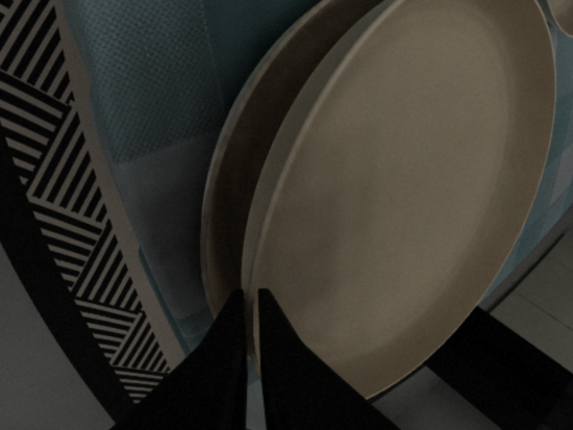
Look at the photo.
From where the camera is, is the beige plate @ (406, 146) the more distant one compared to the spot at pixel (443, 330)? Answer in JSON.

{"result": false}

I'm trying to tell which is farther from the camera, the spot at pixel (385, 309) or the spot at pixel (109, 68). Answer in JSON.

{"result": "spot at pixel (385, 309)"}

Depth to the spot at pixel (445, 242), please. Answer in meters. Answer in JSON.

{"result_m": 0.210}

